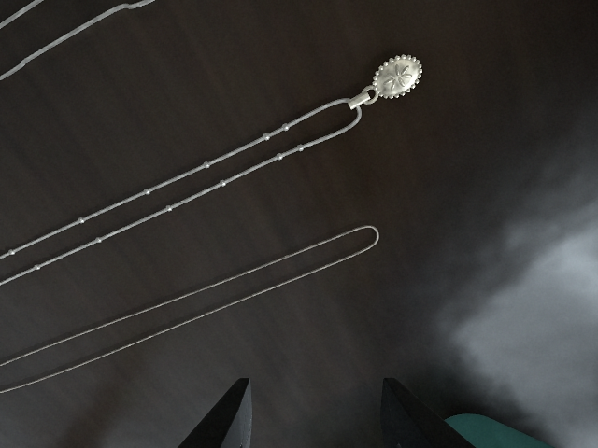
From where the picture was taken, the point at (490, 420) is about 0.17 metres away.
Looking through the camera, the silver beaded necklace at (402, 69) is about 0.11 metres away.
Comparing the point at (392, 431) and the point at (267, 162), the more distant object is the point at (267, 162).
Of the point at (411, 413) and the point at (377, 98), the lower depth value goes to the point at (411, 413).
